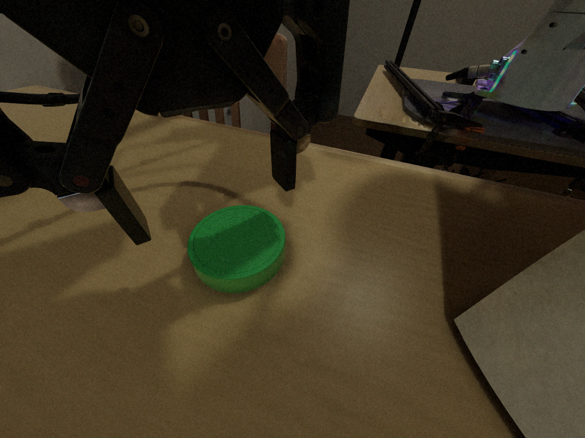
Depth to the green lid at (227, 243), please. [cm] 15.2 centimeters
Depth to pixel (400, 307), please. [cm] 14.3 centimeters
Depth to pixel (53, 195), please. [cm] 20.7 centimeters
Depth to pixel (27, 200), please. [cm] 20.1 centimeters
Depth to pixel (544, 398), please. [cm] 9.0 centimeters
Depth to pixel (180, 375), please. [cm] 11.2 centimeters
